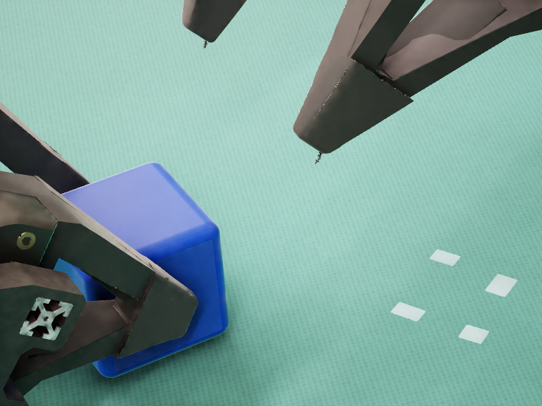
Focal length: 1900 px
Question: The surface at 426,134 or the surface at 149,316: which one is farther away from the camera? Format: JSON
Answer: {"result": "surface at 426,134"}

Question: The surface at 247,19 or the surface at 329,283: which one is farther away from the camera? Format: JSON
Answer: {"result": "surface at 247,19"}

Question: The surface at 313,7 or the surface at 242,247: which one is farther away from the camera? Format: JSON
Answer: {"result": "surface at 313,7"}

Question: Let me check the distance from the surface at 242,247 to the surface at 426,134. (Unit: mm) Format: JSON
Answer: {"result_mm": 83}

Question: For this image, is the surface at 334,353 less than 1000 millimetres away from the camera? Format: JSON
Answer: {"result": true}

